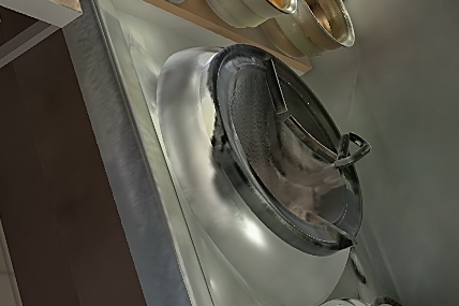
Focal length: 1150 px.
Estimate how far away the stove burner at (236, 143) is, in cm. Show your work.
True span ≈ 53.0 cm
Edge pixels: (160, 70), (349, 251)
Span in the image = sqrt((349 - 160)^2 + (251 - 70)^2) = 262 px
Distance = focal length * true span / span in the image = 1150 * 53.0 / 262 = 232.6 cm
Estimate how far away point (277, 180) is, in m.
2.524
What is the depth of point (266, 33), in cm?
275.3
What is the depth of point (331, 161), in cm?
251.8
